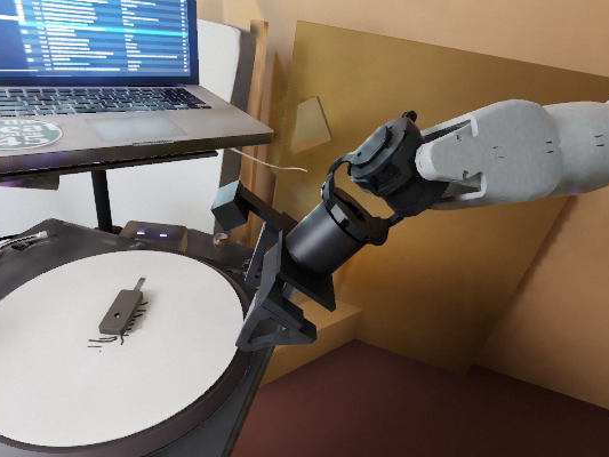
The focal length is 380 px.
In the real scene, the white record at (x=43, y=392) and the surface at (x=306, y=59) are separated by 1199 millimetres, point to point.
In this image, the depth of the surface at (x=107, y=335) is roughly 432 millimetres.
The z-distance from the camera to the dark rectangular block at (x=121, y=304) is 462 millimetres.
